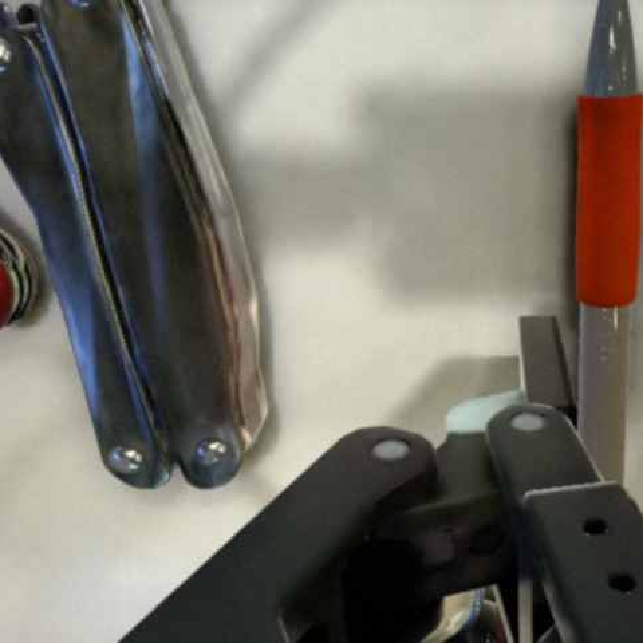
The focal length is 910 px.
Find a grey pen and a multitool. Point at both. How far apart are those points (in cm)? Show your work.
Grey pen: at (608, 123), depth ~ 15.7 cm
Multitool: at (99, 210), depth ~ 16.0 cm
Offset across the image ~ 9.0 cm
Depth offset = 16.0 - 15.7 = 0.3 cm
Distance = sqrt(offset across the image**2 + depth offset**2) = sqrt(9.0**2 + 0.3**2) = 9.0 cm
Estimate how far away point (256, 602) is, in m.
0.092
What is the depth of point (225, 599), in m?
0.092
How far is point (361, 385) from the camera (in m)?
0.190
